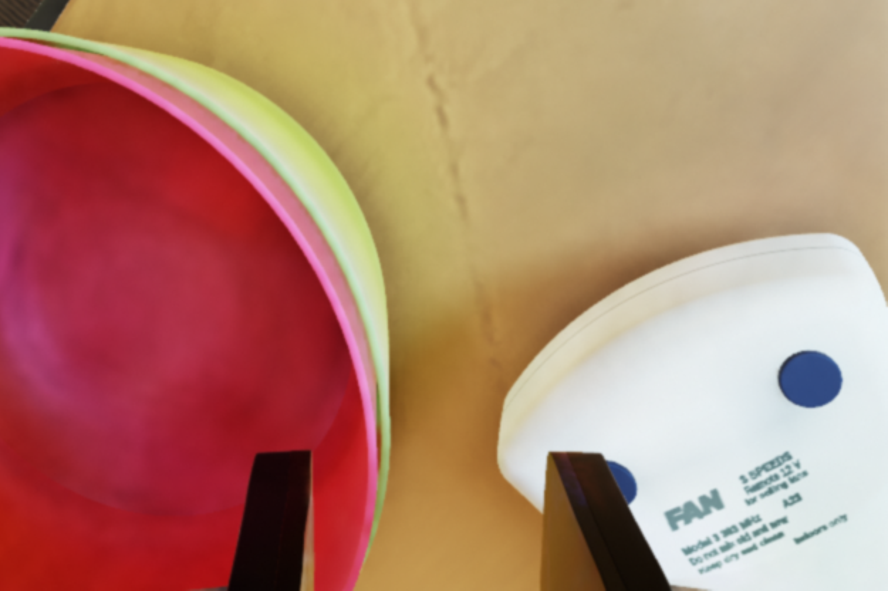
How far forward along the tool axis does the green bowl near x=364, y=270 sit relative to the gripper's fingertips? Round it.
~4cm.
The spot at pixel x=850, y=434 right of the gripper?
Yes.
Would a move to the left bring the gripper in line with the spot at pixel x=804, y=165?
No.
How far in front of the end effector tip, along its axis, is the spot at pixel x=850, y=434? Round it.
~2cm.
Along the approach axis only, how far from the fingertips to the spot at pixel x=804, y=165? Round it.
~6cm.
